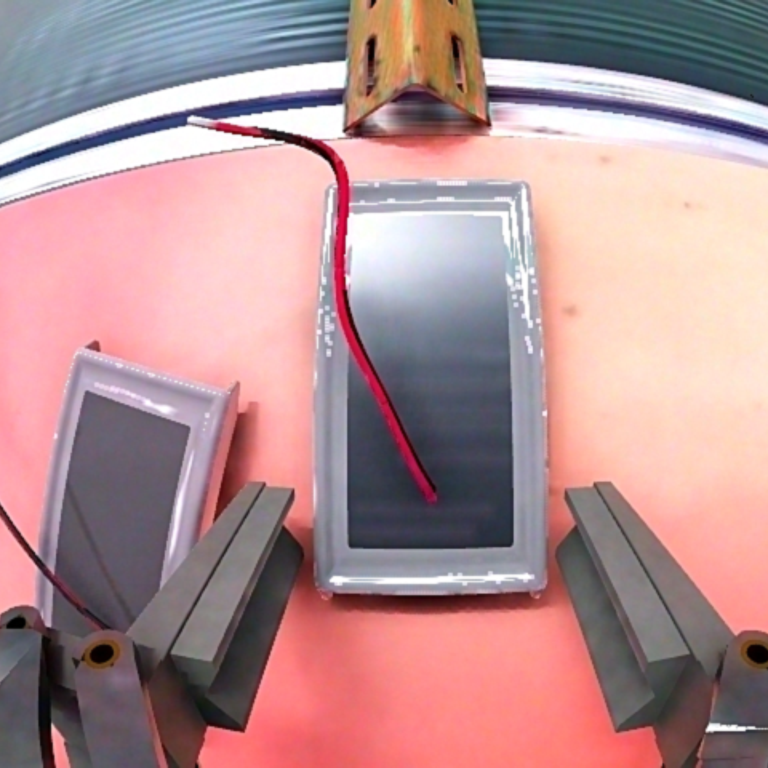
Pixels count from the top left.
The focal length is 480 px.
> Estimate the left/right move needed to align the gripper with pixel [197, 368]. No need to be exact.
3 inches to the left.
> Need the left-right offset of pixel [36, 360] wrt the fingertips. No need to be exact.
6 inches to the left.
> whats the distance gripper tips -> the brown slotted bar @ [407, 44]
No need to be exact.
6 inches.
> Determine if the end effector, advanced 2 inches along its pointing direction, would still be short of pixel [197, 368].
No.
> Would a 0.6 inches advance of the TCP along its approach vector fall short of pixel [36, 360]?
Yes.
